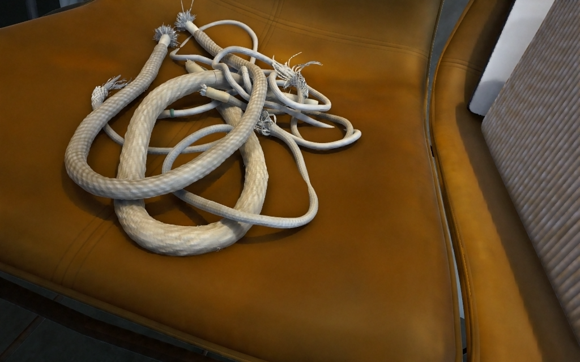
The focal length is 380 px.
Query: Determine whether point [101, 112] is positioned farther from the camera than the braided white rope @ [102, 186]. Write 1 for yes and 0 for no.
Result: 1
Query: The thick white rope @ [155, 240] — depth? Round it.
Result: 0.23m
Query: Say the depth of the medium white cord @ [203, 203]. Round it.
Result: 0.25m
Query: How much is the distance from the thick white rope @ [155, 240] to the medium white cord @ [203, 203]? Round it.
Result: 0.04m
Query: Do you think point [515, 154] or point [399, 25] is closer to the camera?
Result: point [515, 154]
